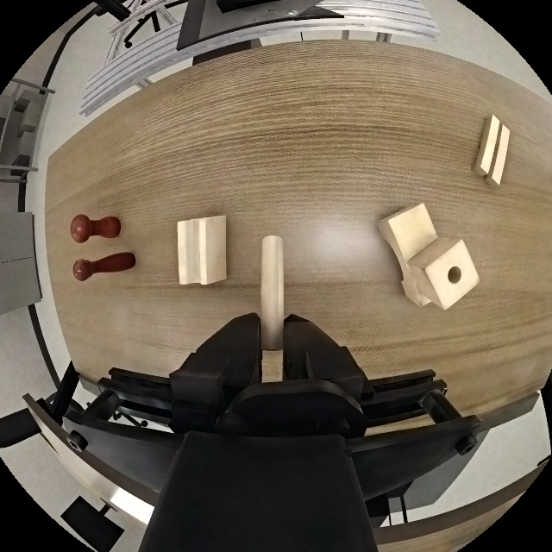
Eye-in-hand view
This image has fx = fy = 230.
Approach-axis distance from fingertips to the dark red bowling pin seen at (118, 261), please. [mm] 91 millimetres
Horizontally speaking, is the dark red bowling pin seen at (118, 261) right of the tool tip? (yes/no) no
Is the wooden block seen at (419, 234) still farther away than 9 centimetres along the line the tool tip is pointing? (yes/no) no
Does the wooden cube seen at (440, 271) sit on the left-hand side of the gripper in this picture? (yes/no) no
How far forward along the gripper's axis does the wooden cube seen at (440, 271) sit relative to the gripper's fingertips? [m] 0.010 metres
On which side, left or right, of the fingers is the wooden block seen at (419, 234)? right
